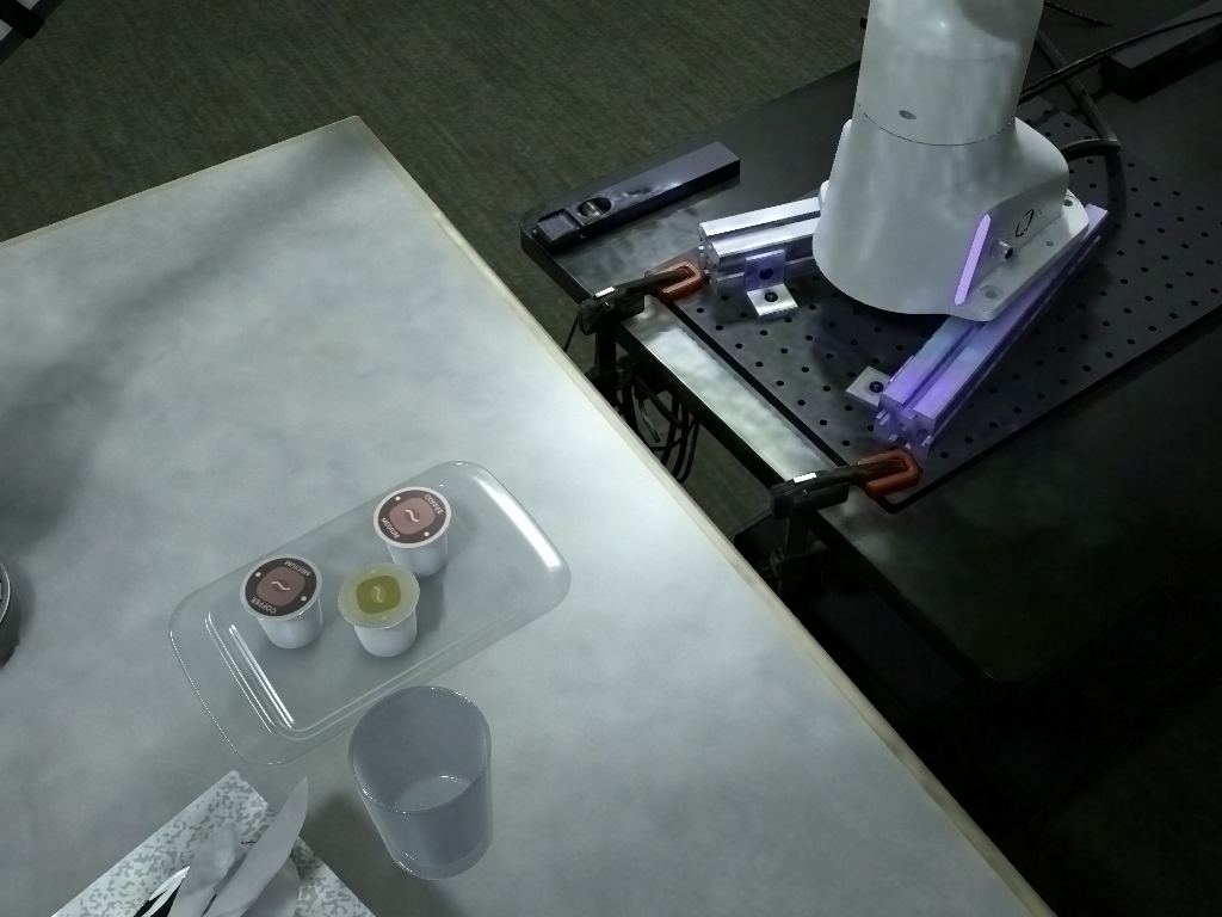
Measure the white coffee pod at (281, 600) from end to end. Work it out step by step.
Real size ≈ 5.9 cm
Edges: (281, 555), (281, 646)
Apparent size = 646 − 555 = 91 px
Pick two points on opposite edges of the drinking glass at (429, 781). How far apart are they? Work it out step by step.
Real size ≈ 7.1 cm
Edges: (368, 812), (491, 751)
Apparent size = √((491 − 368)² + (812 − 751)²) = 137 px
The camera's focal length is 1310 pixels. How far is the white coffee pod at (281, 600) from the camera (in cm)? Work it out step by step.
Depth = focal length × real size / apparent size = 1310 × 5.9 / 91 = 84.9 cm
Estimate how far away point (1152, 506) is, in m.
0.947
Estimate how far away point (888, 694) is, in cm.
104.2
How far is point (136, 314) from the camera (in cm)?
106.2
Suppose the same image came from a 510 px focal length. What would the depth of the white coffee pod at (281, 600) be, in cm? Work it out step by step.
Depth = focal length × real size / apparent size = 510 × 5.9 / 91 = 33.1 cm
